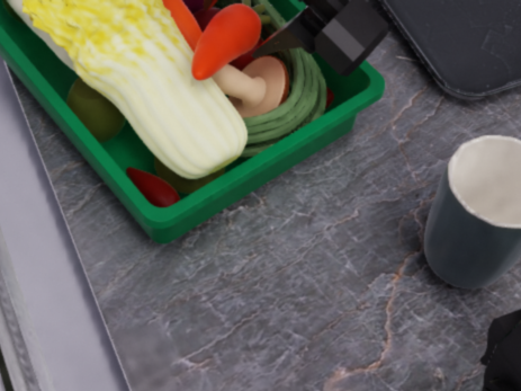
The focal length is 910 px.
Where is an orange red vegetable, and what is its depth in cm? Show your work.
Pixel: (225, 25)
Edges: (212, 17), (239, 56)
Apparent size = sqrt((239 - 212)^2 + (56 - 17)^2) = 47 px
Actual size ≈ 4.0 cm
Depth = focal length * actual size / apparent size = 910 * 4.0 / 47 = 77.4 cm
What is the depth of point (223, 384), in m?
0.68
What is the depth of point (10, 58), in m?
0.76
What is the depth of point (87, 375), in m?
0.81
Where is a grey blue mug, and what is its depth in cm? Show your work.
Pixel: (487, 185)
Edges: (466, 288), (516, 138)
Apparent size = sqrt((516 - 466)^2 + (288 - 138)^2) = 158 px
Actual size ≈ 12.4 cm
Depth = focal length * actual size / apparent size = 910 * 12.4 / 158 = 71.4 cm
